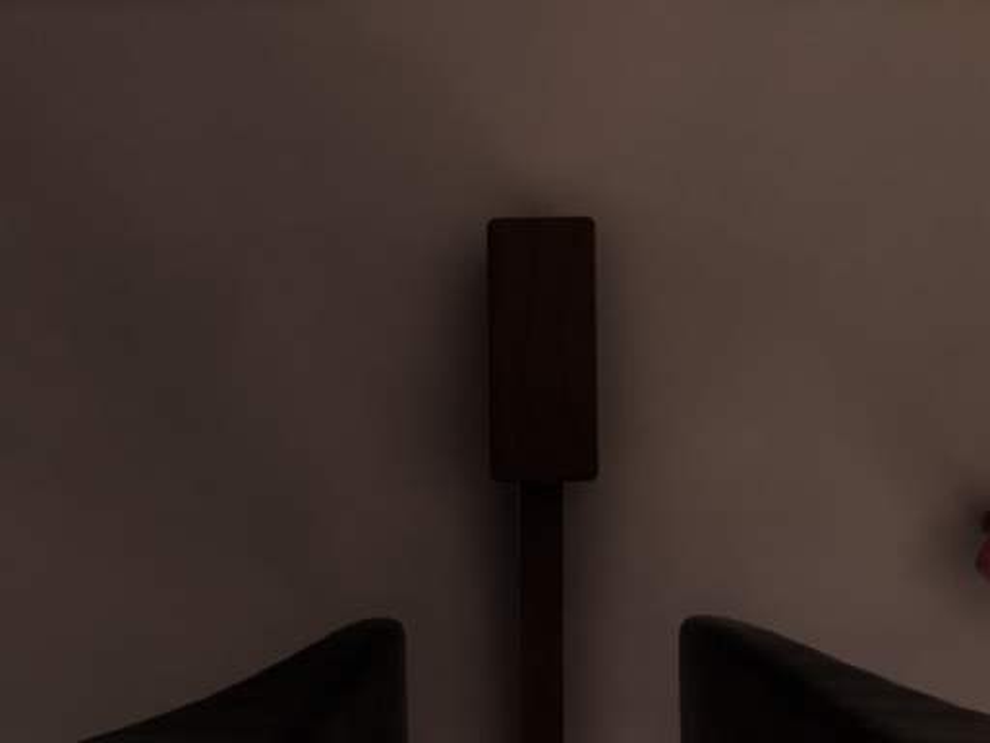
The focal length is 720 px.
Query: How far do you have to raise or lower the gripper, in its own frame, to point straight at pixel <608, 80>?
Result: Up: 86 mm.
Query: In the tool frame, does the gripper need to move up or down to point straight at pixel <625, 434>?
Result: Up.
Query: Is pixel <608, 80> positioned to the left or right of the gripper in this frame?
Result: Right.
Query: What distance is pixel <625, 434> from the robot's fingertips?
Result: 41 mm.
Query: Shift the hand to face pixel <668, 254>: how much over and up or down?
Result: Right: 21 mm, up: 59 mm.
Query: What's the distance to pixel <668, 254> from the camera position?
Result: 111 mm.
